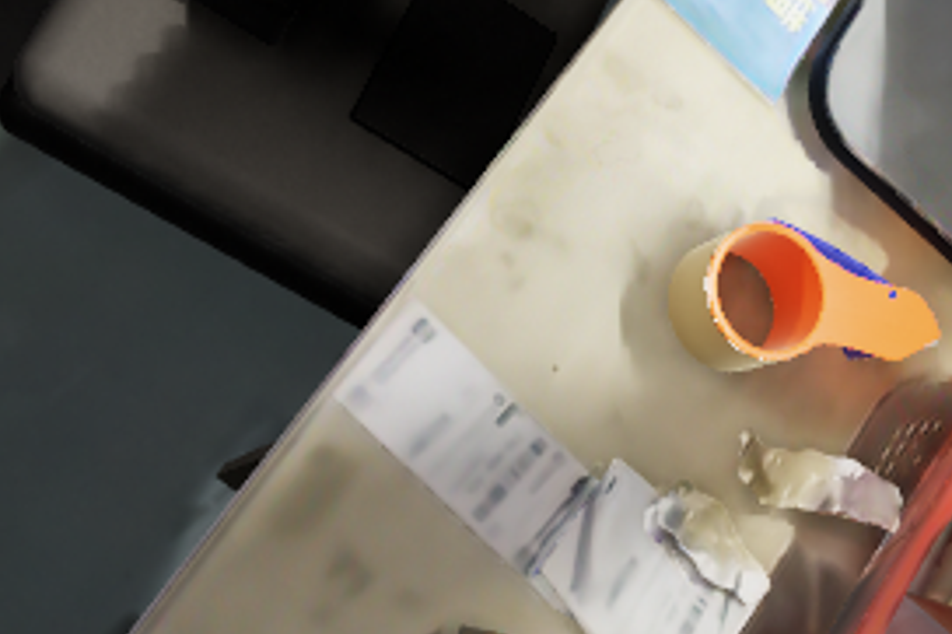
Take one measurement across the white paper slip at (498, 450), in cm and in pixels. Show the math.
Real span ≈ 7.1 cm
Endpoints: (448, 503), (531, 416)
Span in pixels = √((531 − 448)² + (503 − 416)²) = 120 px
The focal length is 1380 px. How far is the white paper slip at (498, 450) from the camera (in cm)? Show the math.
Depth = focal length × real span / span in pixels = 1380 × 7.1 / 120 = 81.7 cm
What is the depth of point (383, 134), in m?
1.35
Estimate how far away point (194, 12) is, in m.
1.30
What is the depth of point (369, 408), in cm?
76.3
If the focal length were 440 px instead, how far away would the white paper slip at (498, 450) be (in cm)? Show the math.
Depth = focal length × real span / span in pixels = 440 × 7.1 / 120 = 26.0 cm
